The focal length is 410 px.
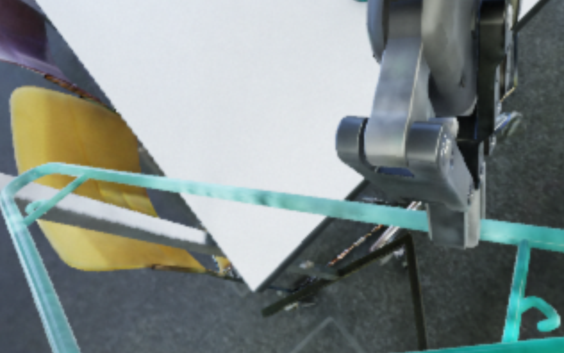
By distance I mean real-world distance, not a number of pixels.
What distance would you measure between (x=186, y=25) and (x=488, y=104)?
787 mm

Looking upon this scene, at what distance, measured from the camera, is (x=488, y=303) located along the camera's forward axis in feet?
3.420

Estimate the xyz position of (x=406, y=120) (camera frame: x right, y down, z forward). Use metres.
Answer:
(0.028, -0.012, 0.085)

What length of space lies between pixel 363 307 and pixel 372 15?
1.233 metres

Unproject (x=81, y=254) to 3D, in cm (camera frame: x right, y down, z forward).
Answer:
(-31.4, 13.2, 76.8)

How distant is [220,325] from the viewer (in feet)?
4.704

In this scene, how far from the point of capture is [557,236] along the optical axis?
14.3 cm

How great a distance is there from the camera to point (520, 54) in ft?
3.985

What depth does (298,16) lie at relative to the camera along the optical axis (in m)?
0.705

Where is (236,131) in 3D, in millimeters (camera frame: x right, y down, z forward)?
(-57, -73, 689)

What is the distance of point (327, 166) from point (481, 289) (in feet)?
2.545

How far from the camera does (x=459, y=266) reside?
1111mm

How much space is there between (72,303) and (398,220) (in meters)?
1.844

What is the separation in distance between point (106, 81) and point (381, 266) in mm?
865

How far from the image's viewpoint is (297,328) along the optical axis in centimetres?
129.8

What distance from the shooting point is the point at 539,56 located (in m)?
1.181

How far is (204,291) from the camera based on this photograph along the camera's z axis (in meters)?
1.506
